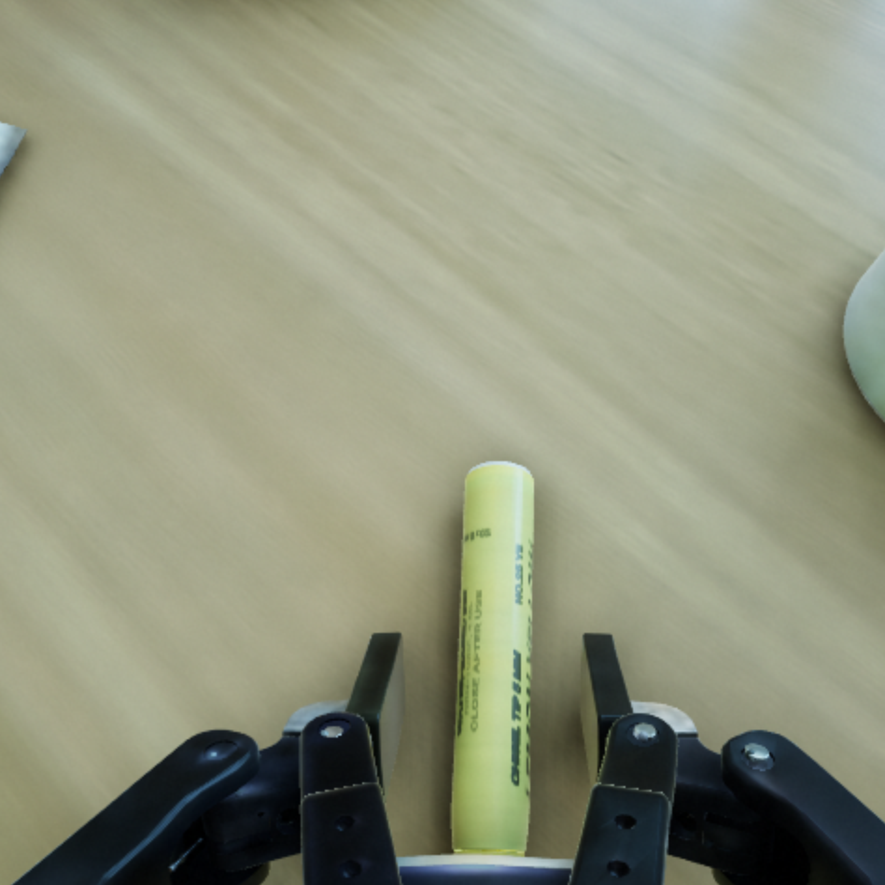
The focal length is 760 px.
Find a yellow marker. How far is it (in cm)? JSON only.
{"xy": [484, 678], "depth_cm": 17.1}
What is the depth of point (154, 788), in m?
0.12
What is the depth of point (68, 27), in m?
0.30
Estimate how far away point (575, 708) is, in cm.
18.6
